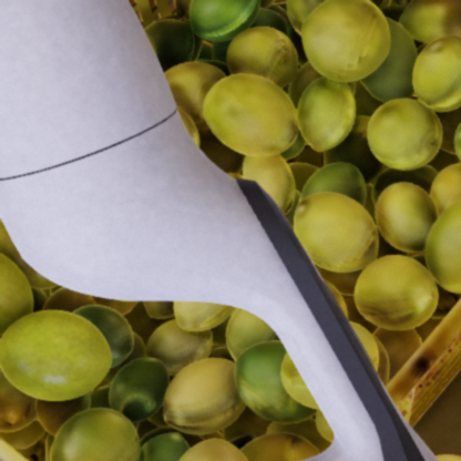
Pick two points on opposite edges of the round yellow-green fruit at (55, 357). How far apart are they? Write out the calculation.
True size ≈ 5.9 cm
Edge pixels: (55, 310), (55, 400)
Size in the image = 400 - 310 = 90 px
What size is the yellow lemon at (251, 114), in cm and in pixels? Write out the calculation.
True size ≈ 6.8 cm
Edge pixels: (211, 88), (293, 142)
Size in the image = √((293 - 211)² + (142 - 88)²) = 98 px
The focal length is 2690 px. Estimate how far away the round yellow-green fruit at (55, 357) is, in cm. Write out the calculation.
Distance from the camera = focal length × true size / size in the image = 2690 × 5.9 / 90 = 176.3 cm
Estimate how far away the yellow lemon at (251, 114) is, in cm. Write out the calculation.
Distance from the camera = focal length × true size / size in the image = 2690 × 6.8 / 98 = 186.7 cm
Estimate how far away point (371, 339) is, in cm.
176.2
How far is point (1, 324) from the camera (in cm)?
177.4
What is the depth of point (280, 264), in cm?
143.9
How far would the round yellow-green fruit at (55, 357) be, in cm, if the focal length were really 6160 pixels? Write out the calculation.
Distance from the camera = focal length × true size / size in the image = 6160 × 5.9 / 90 = 403.8 cm
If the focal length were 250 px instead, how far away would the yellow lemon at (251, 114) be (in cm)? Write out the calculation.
Distance from the camera = focal length × true size / size in the image = 250 × 6.8 / 98 = 17.3 cm
